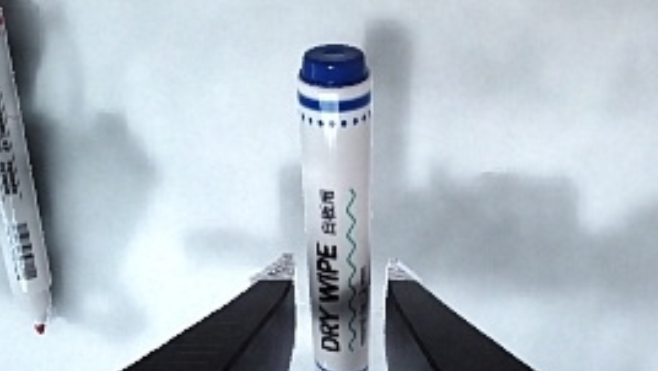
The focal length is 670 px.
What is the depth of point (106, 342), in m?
0.282
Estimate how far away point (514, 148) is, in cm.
20.9
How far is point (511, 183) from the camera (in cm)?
21.4
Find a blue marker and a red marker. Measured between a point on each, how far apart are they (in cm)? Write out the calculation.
Blue marker: at (347, 362), depth ≈ 16.7 cm
Red marker: at (33, 288), depth ≈ 26.0 cm
Offset in the image plane ≈ 12.5 cm
Depth offset = 26.0 - 16.7 = 9.3 cm
Straight-line distance = √(offset in the image plane² + depth offset²) = √(12.5² + 9.3²) = 15.6 cm
